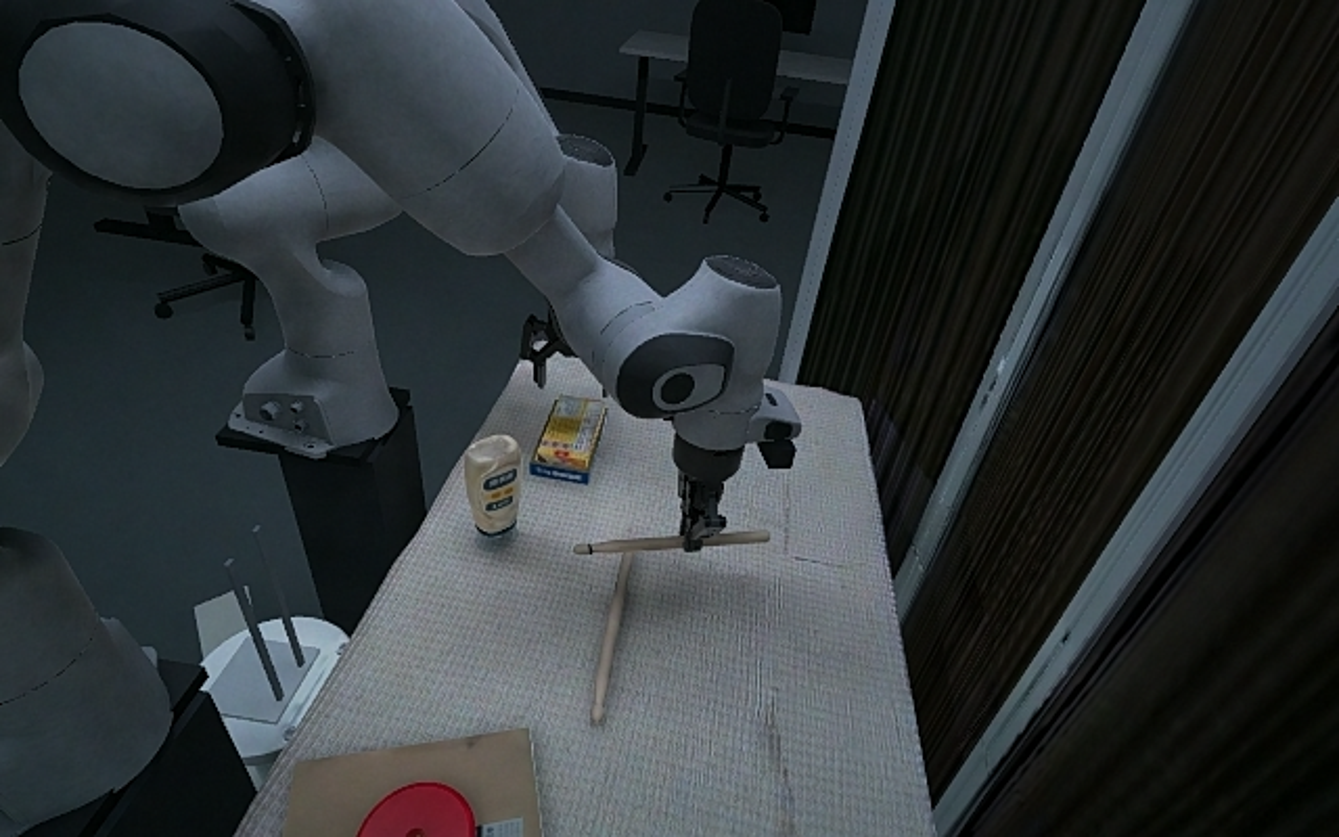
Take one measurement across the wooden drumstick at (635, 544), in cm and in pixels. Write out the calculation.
Physical size ≈ 12.5 cm
Endpoints: (573, 549), (681, 542)
Size in pixels = √((681 - 573)² + (549 - 542)²) = 108 px
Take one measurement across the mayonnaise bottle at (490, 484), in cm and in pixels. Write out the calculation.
Physical size ≈ 6.4 cm
Endpoints: (467, 484), (520, 484)
Size in pixels = 520 - 467 = 53 px
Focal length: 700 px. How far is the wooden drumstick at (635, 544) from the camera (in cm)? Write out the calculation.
Depth = focal length · physical size / size in pixels = 700 · 12.5 / 108 = 81.0 cm
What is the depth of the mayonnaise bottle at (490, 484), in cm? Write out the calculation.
Depth = focal length · physical size / size in pixels = 700 · 6.4 / 53 = 84.5 cm
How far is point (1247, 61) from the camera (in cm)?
63.2
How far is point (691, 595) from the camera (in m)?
0.857
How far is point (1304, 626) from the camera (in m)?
0.487
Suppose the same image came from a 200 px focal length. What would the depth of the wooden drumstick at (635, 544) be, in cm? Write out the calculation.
Depth = focal length · physical size / size in pixels = 200 · 12.5 / 108 = 23.1 cm
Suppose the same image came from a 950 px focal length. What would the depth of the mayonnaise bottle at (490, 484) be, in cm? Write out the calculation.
Depth = focal length · physical size / size in pixels = 950 · 6.4 / 53 = 114.7 cm
